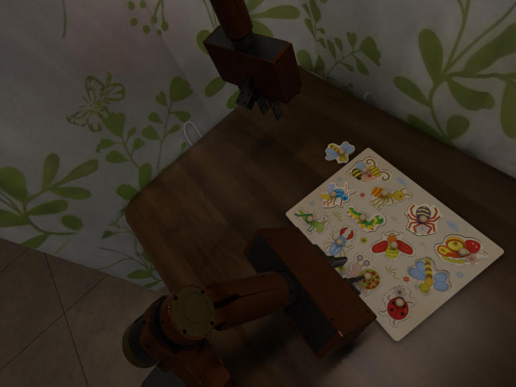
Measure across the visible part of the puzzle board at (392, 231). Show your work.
True span ≈ 29.5 cm
Edge pixels: (339, 169), (450, 297)
Span in pixels = sqrt((450 - 339)^2 + (297 - 169)^2) = 169 px
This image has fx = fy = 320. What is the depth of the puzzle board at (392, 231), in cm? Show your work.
Depth = focal length * true span / span in pixels = 320 * 29.5 / 169 = 55.9 cm
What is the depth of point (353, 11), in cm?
55.4
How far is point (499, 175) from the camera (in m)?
0.56
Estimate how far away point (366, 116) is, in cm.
71.1
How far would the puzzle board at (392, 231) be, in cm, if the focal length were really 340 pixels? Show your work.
Depth = focal length * true span / span in pixels = 340 * 29.5 / 169 = 59.3 cm
